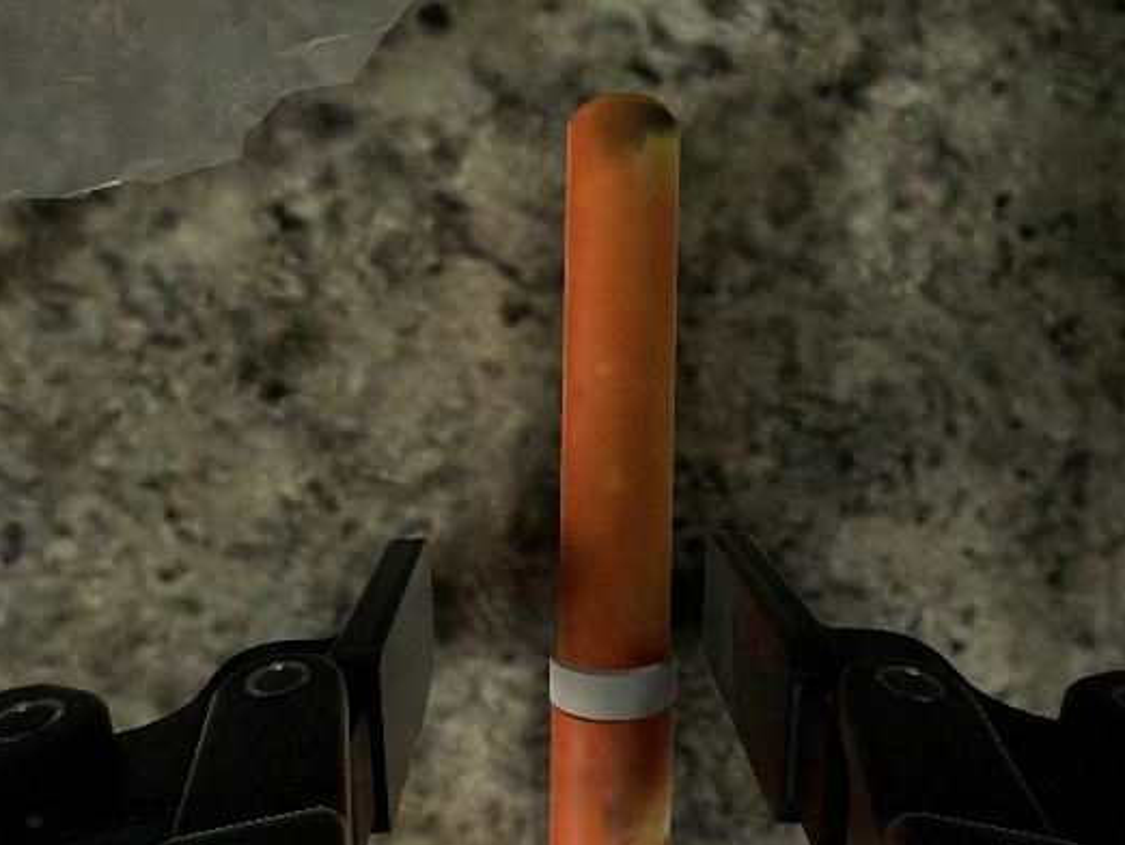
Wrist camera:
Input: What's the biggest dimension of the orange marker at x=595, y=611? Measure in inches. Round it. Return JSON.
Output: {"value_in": 3}
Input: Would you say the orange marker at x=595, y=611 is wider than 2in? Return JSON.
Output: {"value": false}
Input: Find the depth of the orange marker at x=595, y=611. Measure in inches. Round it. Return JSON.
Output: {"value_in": 4}
